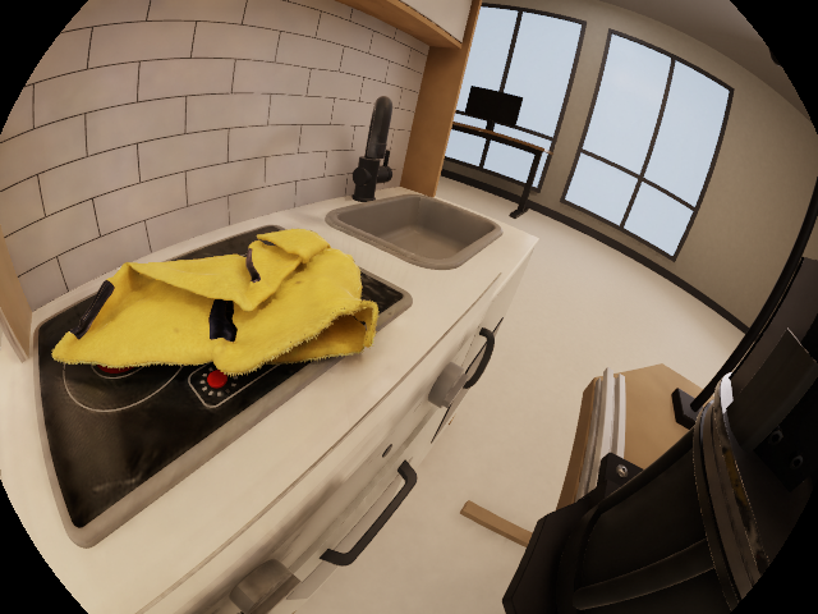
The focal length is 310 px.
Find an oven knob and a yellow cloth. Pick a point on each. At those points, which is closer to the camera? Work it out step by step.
Oven knob: pixel (436, 397), depth: about 22.0 cm
Yellow cloth: pixel (283, 294), depth: about 17.9 cm
Comparison: 17.9 < 22.0
Answer: yellow cloth
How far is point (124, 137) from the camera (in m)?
0.149
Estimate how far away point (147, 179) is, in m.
0.190
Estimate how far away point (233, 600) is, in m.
0.076
